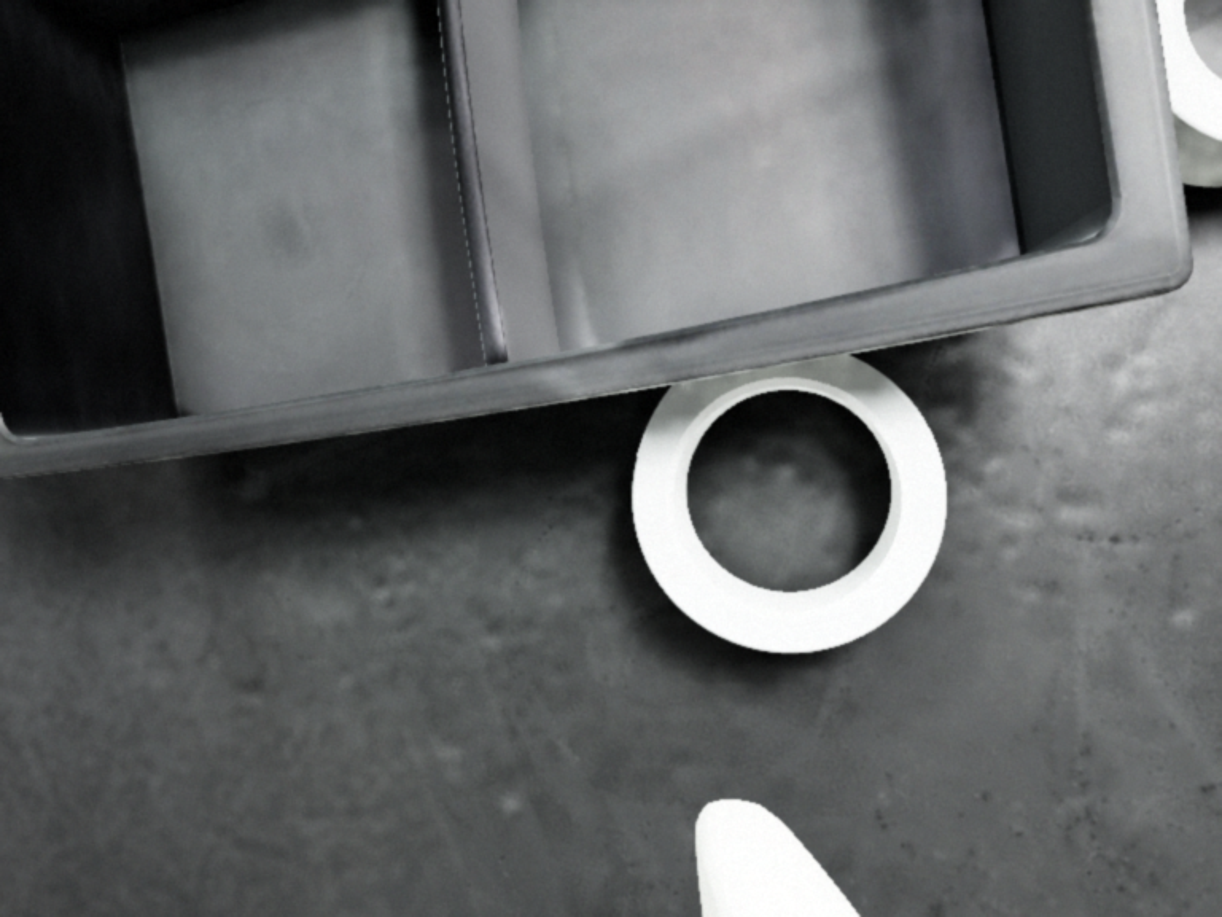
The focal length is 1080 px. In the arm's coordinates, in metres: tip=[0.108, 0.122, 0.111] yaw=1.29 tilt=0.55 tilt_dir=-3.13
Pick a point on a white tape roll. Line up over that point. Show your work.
White tape roll: pixel (925, 476)
Where the gripper would land: (644, 683)
Gap right in the picture: about 0.046 m
Gap up in the picture: about 0.037 m
Picture right, in the arm's axes = (cos(yaw), sin(yaw)) = (cos(1.29), sin(1.29)) = (0.277, 0.961)
Picture up, in the arm's axes = (-sin(yaw), cos(yaw)) = (-0.961, 0.277)
Move = gap right * picture right + gap up * picture up = 0.046 * (0.277, 0.961) + 0.037 * (-0.961, 0.277) = (-0.023, 0.054) m
Goal = tip + move = (0.108, 0.122) + (-0.023, 0.054) = (0.085, 0.176) m
Length of the move = sqrt((-0.023)^2 + 0.054^2) = 0.059 m
Lined up before the move (within 0.02 m)? 0.059 >= 0.02, so no
